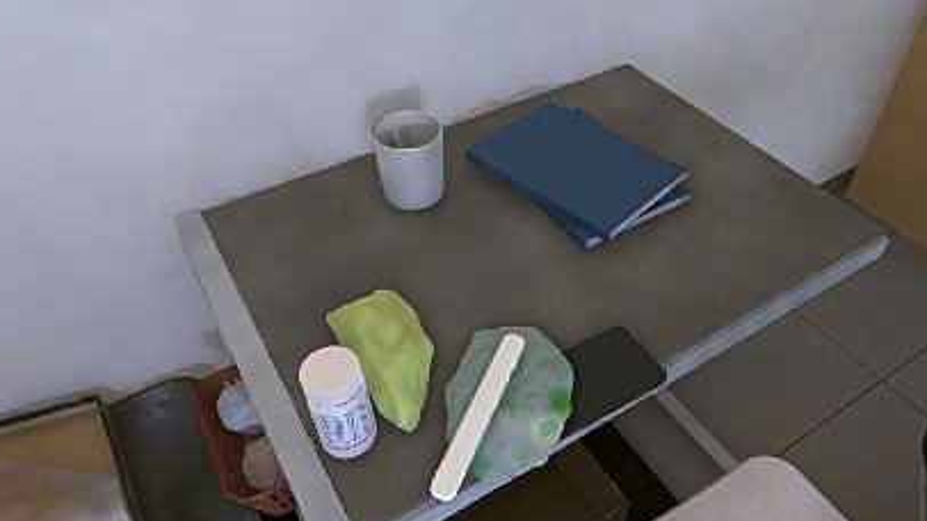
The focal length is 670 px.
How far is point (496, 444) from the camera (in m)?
0.53
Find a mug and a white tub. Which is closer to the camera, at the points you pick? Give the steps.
Mug: at (418, 172), depth ≈ 72.1 cm
White tub: at (355, 430), depth ≈ 51.8 cm
Compare the depths: 51.8 < 72.1
Answer: white tub
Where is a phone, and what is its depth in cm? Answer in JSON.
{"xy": [610, 359], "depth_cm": 60.2}
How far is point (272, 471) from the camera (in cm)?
69.8
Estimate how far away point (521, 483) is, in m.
1.15
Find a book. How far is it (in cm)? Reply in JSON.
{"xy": [626, 172], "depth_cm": 76.3}
